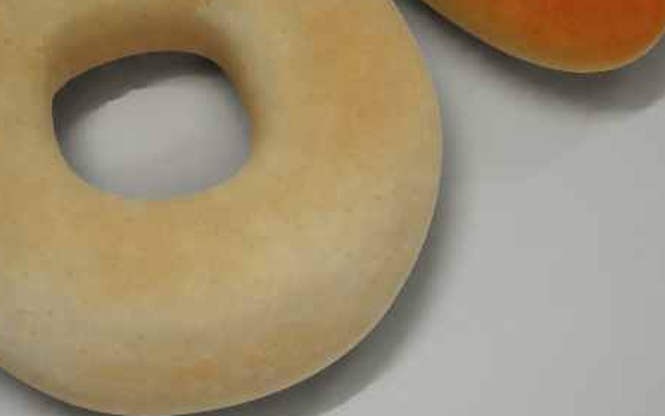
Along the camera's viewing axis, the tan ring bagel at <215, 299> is thirty-six centimetres out.
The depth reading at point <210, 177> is forty-one centimetres.
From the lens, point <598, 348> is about forty centimetres away.
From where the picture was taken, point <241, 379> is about thirty-seven centimetres away.
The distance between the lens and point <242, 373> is thirty-seven centimetres.
